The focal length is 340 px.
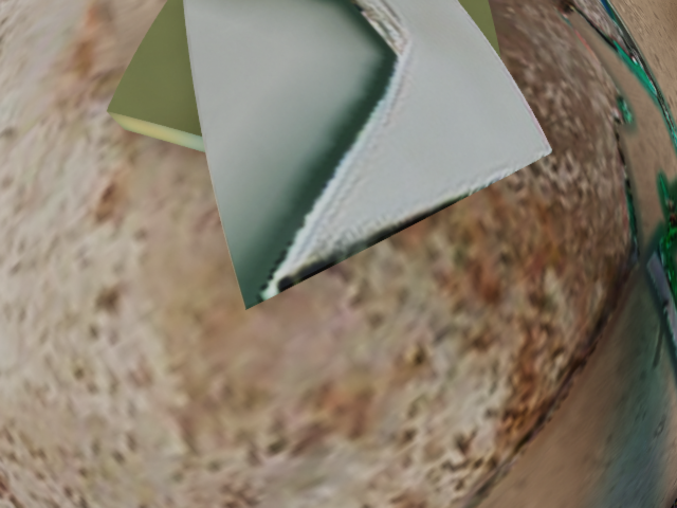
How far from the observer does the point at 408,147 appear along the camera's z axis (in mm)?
78

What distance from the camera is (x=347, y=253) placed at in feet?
0.243

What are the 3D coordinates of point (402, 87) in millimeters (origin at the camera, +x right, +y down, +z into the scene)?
(17, -43, 79)

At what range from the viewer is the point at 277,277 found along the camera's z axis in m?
0.071

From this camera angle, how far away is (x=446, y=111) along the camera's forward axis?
8.1 centimetres

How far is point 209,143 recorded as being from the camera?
6.9cm

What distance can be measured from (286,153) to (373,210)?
0.077 feet

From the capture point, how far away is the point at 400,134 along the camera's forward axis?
0.078 m

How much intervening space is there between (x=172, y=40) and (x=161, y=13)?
13 millimetres

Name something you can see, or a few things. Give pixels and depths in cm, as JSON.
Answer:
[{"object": "flat white plate", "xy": [354, 85], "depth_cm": 7.6}]

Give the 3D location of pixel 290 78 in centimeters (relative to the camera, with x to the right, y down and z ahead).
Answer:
(-1.2, -4.2, 7.3)

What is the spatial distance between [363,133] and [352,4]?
0.140 feet

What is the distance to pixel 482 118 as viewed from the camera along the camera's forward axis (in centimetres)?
8.4

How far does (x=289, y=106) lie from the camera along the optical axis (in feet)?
0.239
